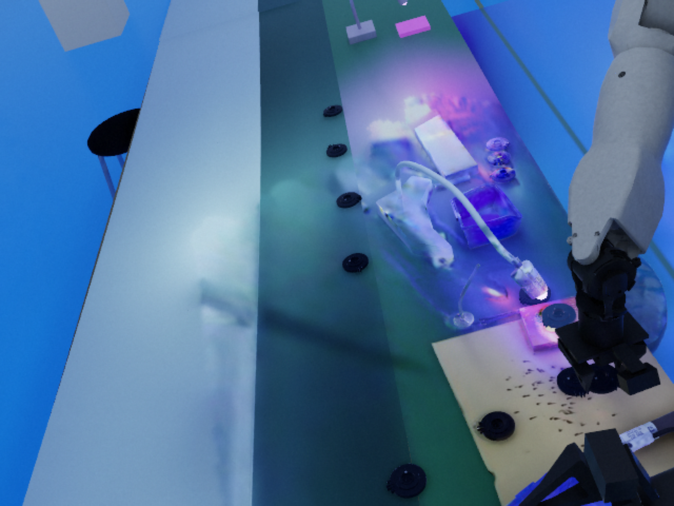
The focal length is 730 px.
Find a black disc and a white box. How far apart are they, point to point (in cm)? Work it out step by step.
Black disc: pixel (403, 478), depth ≈ 107.1 cm
White box: pixel (433, 138), depth ≈ 173.9 cm
Offset across the image ≈ 61.5 cm
Depth offset = 173.9 - 107.1 = 66.8 cm
Distance = sqrt(offset across the image^2 + depth offset^2) = sqrt(61.5^2 + 66.8^2) = 90.8 cm
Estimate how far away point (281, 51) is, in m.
2.456
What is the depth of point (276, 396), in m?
1.266
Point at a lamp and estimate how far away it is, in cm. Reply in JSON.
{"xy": [530, 275], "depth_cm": 114.9}
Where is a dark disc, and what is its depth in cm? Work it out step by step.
Position in the image: (565, 316)
Edges: (542, 316), (576, 316)
Apparent size = 576 - 542 = 34 px
True size ≈ 5.3 cm
Depth = focal length * true size / apparent size = 730 * 5.3 / 34 = 113.8 cm
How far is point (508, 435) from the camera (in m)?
1.077
